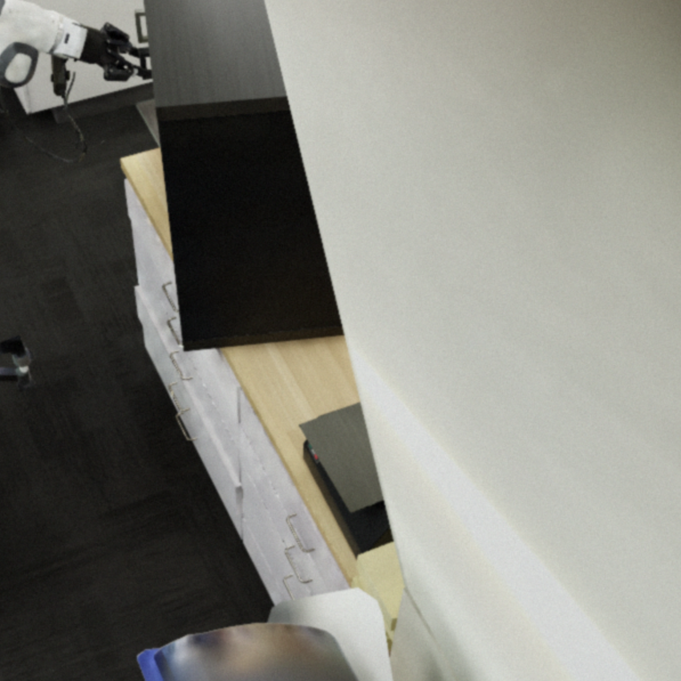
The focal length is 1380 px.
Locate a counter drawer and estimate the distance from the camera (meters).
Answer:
(179, 383), 3.866 meters

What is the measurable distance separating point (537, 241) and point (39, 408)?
281.7 cm

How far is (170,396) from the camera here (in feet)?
13.539

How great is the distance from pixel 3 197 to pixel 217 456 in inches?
61.91

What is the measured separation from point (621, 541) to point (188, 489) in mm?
2493

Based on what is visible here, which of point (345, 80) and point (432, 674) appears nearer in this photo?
point (345, 80)

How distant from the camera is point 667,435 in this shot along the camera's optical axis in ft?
4.989

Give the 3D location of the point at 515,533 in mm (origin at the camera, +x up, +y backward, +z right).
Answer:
(-282, -2005, 255)

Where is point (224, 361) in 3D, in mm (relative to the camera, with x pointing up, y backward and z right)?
(-50, -3332, -280)

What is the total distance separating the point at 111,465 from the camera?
13.440 feet

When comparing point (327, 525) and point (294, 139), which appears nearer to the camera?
point (294, 139)

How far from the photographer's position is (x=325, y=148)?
2248mm

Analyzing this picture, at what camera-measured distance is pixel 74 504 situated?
400.3cm

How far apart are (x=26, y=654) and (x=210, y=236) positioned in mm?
1392

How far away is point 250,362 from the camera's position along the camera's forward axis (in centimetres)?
327.9

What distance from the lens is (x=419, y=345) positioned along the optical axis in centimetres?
213.0

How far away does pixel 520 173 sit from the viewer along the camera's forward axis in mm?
1657

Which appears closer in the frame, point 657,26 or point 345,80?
point 657,26
